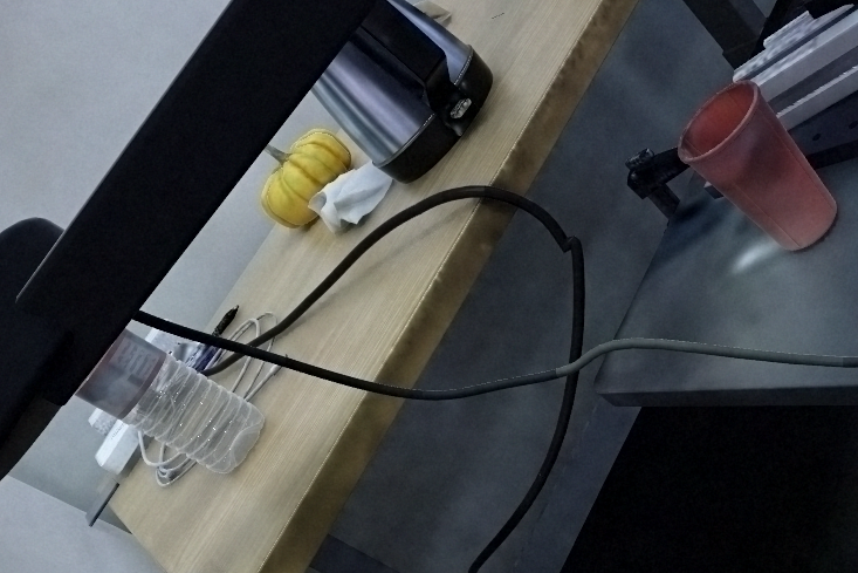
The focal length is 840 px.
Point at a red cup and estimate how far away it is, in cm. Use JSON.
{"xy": [734, 137], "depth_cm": 41.7}
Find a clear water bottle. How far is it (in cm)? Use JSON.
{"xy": [166, 383], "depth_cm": 65.3}
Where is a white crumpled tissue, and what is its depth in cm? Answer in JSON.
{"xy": [354, 185], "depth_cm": 85.9}
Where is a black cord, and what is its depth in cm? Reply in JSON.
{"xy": [549, 222], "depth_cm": 60.9}
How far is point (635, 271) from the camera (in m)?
1.767
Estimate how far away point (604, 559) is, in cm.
160.0
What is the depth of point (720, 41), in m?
1.346
